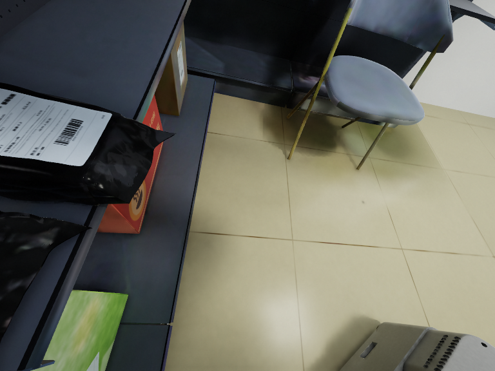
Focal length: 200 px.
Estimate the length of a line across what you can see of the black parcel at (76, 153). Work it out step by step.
True span ~ 13.4 cm
Endpoints: (65, 202), (89, 103)
Span in pixels = sqrt((89 - 65)**2 + (202 - 103)**2) = 102 px
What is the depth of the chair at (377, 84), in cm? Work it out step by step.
True span ~ 47.8 cm
Endpoints: (328, 57), (424, 110)
Span in pixels = sqrt((424 - 328)**2 + (110 - 57)**2) = 110 px
Depth = focal length * true span / span in pixels = 200 * 47.8 / 110 = 86.9 cm
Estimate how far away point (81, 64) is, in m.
0.38
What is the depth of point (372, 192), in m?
1.20
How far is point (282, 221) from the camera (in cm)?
99.4
